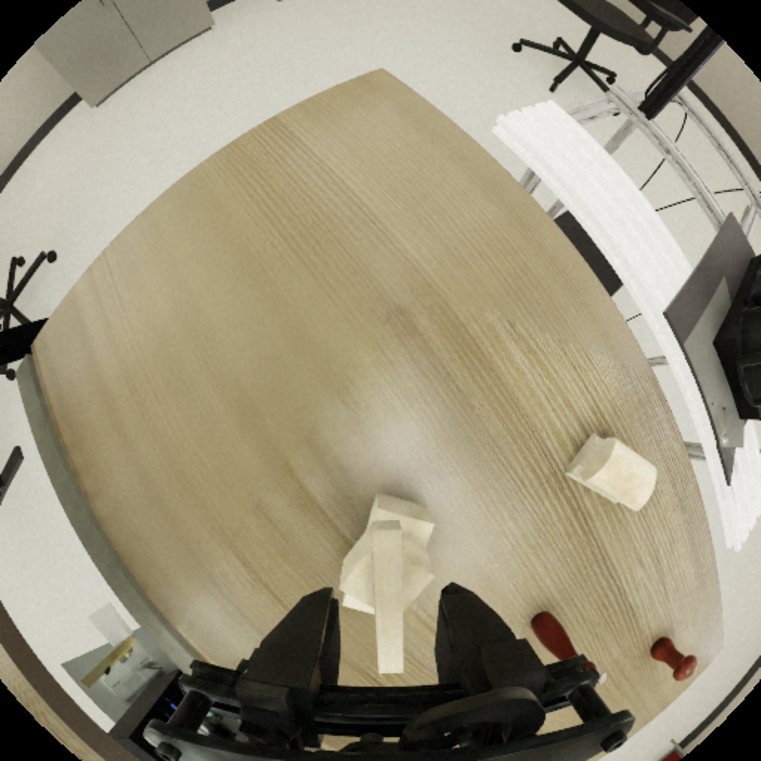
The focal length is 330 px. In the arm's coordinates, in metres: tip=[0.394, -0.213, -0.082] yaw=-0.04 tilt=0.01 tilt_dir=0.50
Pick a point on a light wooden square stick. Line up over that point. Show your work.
Light wooden square stick: at (381, 529)
Spot straight below the gripper: (386, 601)
Error right in the picture ≈ -0.001 m
Error up in the picture ≈ 0.029 m
Picture right, in the arm's axes = (cos(yaw), sin(yaw)) = (cos(-0.04), sin(-0.04)) = (0.999, -0.040)
Picture up, in the arm's axes = (-sin(yaw), cos(yaw)) = (0.040, 0.999)
Move = error right · picture right + error up · picture up = -0.001 · (0.999, -0.040) + 0.029 · (0.040, 0.999) = (0.000, 0.029) m
Goal = tip + move = (0.394, -0.213) + (0.000, 0.029) = (0.394, -0.184) m
Length of the move = √(0.000² + 0.029²) = 0.029 m
Lined up to begin with (within 0.02 m)? 0.029 ≥ 0.02, so no
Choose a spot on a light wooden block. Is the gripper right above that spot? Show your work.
Light wooden block: at (605, 458)
Spot straight below the gripper: (386, 601)
Error right in the picture ≈ 0.126 m
Error up in the picture ≈ 0.037 m
Picture right, in the arm's axes = (cos(yaw), sin(yaw)) = (cos(-0.04), sin(-0.04)) = (0.999, -0.040)
Picture up, in the arm's axes = (-sin(yaw), cos(yaw)) = (0.040, 0.999)
Move = error right · picture right + error up · picture up = 0.126 · (0.999, -0.040) + 0.037 · (0.040, 0.999) = (0.127, 0.032) m
Goal = tip + move = (0.394, -0.213) + (0.127, 0.032) = (0.521, -0.181) m
Length of the move = √(0.127² + 0.032²) = 0.131 m
Lined up (within 0.02 m)? 0.131 ≥ 0.02, so no
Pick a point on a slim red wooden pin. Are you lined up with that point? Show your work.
Slim red wooden pin: at (558, 645)
Spot straight below the gripper: (386, 601)
Error right in the picture ≈ 0.107 m
Error up in the picture ≈ -0.082 m
Picture right, in the arm's axes = (cos(yaw), sin(yaw)) = (cos(-0.04), sin(-0.04)) = (0.999, -0.040)
Picture up, in the arm's axes = (-sin(yaw), cos(yaw)) = (0.040, 0.999)
Move = error right · picture right + error up · picture up = 0.107 · (0.999, -0.040) + (-0.082) · (0.040, 0.999) = (0.104, -0.086) m
Goal = tip + move = (0.394, -0.213) + (0.104, -0.086) = (0.498, -0.299) m
Length of the move = √(0.104² + (-0.086)²) = 0.135 m
Lined up (within 0.02 m)? 0.135 ≥ 0.02, so no
